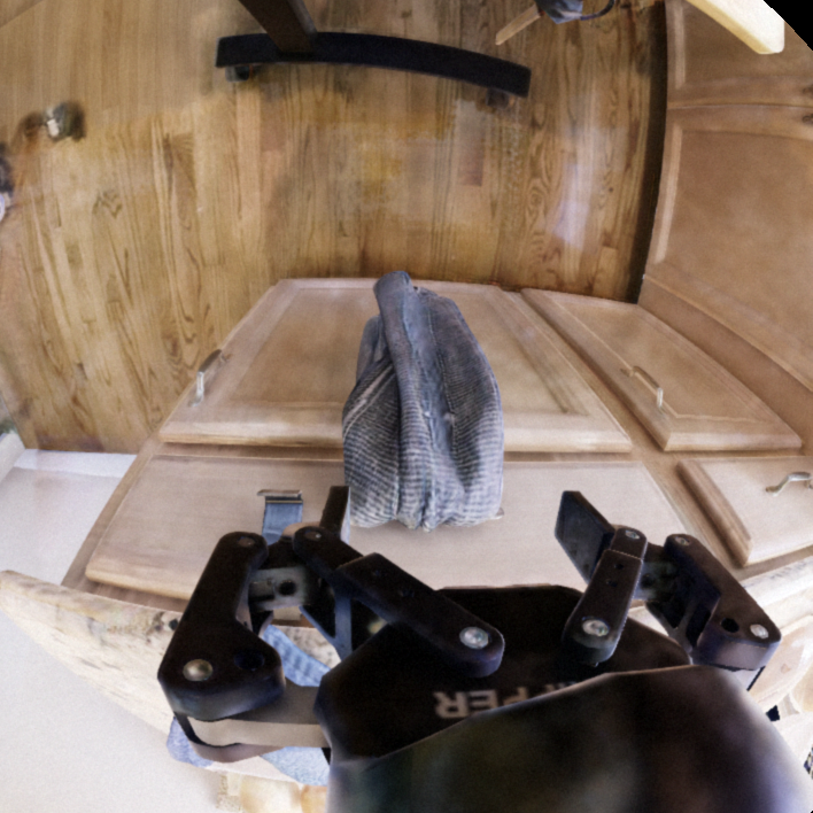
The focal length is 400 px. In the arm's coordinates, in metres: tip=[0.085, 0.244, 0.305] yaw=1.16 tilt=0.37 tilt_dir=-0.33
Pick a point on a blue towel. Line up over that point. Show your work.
Blue towel: pixel (438, 448)
Going straight down, the gripper lands at: (407, 287)
Gap right in the picture: about 0.007 m
Gap up in the picture: about -0.038 m
Picture right, in the arm's axes = (cos(yaw), sin(yaw)) = (cos(1.16), sin(1.16)) = (0.399, 0.917)
Picture up, in the arm's axes = (-sin(yaw), cos(yaw)) = (-0.917, 0.399)
Move = gap right * picture right + gap up * picture up = 0.007 * (0.399, 0.917) + (-0.038) * (-0.917, 0.399) = (0.038, -0.009) m
Target = tip + move = (0.085, 0.244) + (0.038, -0.009) = (0.123, 0.235) m
Length of the move = sqrt(0.038^2 + (-0.009)^2) = 0.039 m
Lined up before the move (within 0.02 m)? 0.039 >= 0.02, so no
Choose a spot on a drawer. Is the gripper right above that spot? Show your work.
Drawer: pixel (750, 496)
Going straight down, the gripper lands at: (407, 287)
Gap right in the picture: about 0.346 m
Gap up in the picture: about -0.087 m
Picture right, in the arm's axes = (cos(yaw), sin(yaw)) = (cos(1.16), sin(1.16)) = (0.399, 0.917)
Picture up, in the arm's axes = (-sin(yaw), cos(yaw)) = (-0.917, 0.399)
Move = gap right * picture right + gap up * picture up = 0.346 * (0.399, 0.917) + (-0.087) * (-0.917, 0.399) = (0.218, 0.283) m
Target = tip + move = (0.085, 0.244) + (0.218, 0.283) = (0.303, 0.527) m
Length of the move = sqrt(0.218^2 + 0.283^2) = 0.357 m
Lined up (within 0.02 m)? 0.357 >= 0.02, so no
